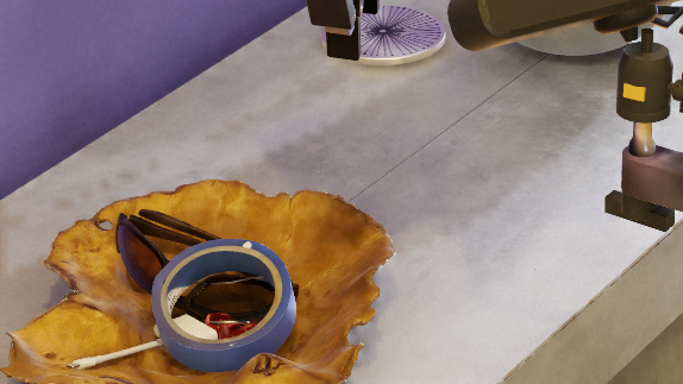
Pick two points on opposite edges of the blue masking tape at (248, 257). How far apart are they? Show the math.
Real size ≈ 9.3 cm
Opposite edges: (156, 323), (292, 286)
Size in pixels = √((292 - 156)² + (323 - 286)²) = 141 px
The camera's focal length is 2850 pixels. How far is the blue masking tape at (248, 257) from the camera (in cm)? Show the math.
Depth = focal length × real size / size in pixels = 2850 × 9.3 / 141 = 188.0 cm
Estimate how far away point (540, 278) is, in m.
2.007
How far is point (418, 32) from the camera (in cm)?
235.2
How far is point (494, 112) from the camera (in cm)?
223.8
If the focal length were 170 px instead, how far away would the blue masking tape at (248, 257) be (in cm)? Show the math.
Depth = focal length × real size / size in pixels = 170 × 9.3 / 141 = 11.2 cm
